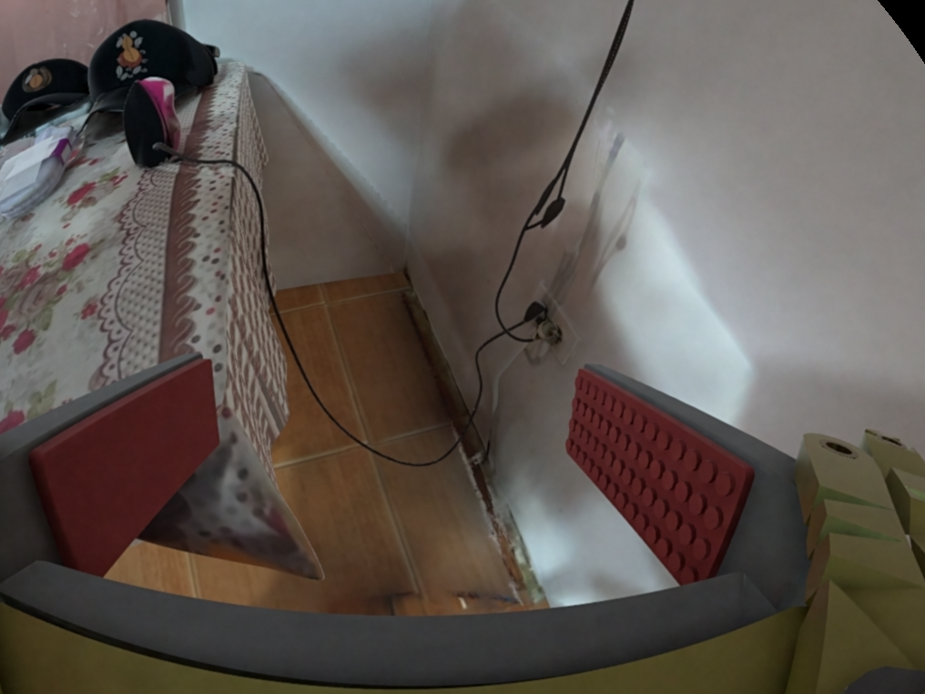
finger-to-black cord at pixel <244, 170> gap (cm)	36.9
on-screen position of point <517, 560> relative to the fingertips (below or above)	below
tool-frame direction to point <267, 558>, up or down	down
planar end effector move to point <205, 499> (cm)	left: 11.0, down: 8.9
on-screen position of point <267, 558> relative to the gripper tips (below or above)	below
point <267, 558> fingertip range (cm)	17.4
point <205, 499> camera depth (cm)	21.6
